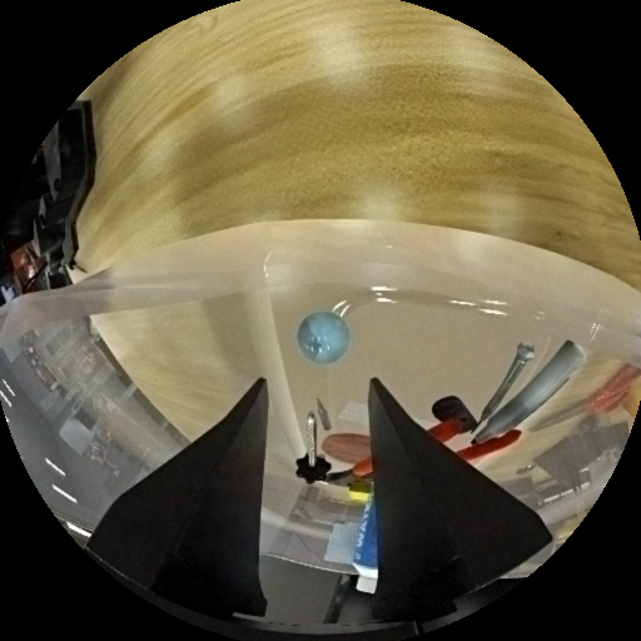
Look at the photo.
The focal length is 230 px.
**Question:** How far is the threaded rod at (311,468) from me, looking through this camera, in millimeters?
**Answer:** From the lens, the threaded rod at (311,468) is about 189 mm away.

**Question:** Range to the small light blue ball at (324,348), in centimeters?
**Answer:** The small light blue ball at (324,348) lies at roughly 9 cm from the camera.

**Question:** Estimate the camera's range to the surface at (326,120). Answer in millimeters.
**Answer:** Measured from the camera, the surface at (326,120) is 61 mm away.

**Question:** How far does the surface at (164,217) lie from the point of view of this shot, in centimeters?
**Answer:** The surface at (164,217) lies at roughly 10 cm from the camera.

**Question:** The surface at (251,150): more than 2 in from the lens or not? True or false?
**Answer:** true

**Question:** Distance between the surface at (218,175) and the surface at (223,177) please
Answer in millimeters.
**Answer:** The real-world distance between the surface at (218,175) and the surface at (223,177) is approximately 3 mm.

